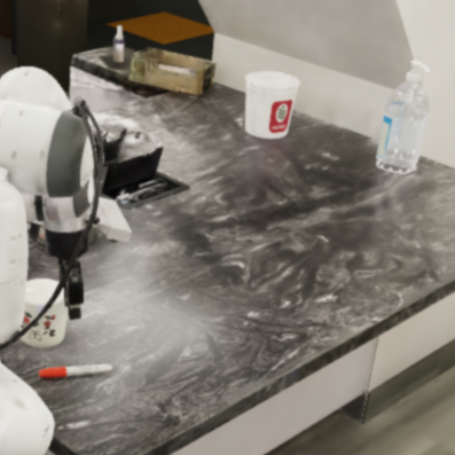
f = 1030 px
<question>In the real world, how long is the brown box at x=175, y=75 in feet?</question>
<answer>0.9</answer>
<question>To pick up the white container, how wide is it across in feet?</question>
<answer>0.5</answer>
<question>If I'm looking through this camera, how far away is the clear plastic bottle at x=410, y=100 in feet?</question>
<answer>8.9</answer>
